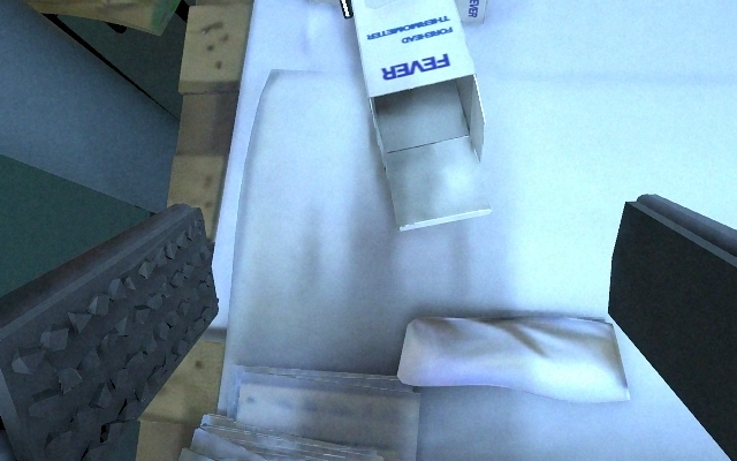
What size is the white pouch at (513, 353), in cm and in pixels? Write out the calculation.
True size ≈ 14.3 cm
Opposite edges: (404, 342), (622, 365)
Size in pixels = √((622 − 404)² + (365 − 342)²) = 219 px
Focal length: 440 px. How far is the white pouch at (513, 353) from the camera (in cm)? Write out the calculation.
Depth = focal length × true size / size in pixels = 440 × 14.3 / 219 = 28.7 cm
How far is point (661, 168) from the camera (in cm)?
32.9
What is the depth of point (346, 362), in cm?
33.5
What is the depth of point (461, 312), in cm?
33.0
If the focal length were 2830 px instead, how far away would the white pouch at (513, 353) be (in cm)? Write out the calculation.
Depth = focal length × true size / size in pixels = 2830 × 14.3 / 219 = 184.8 cm
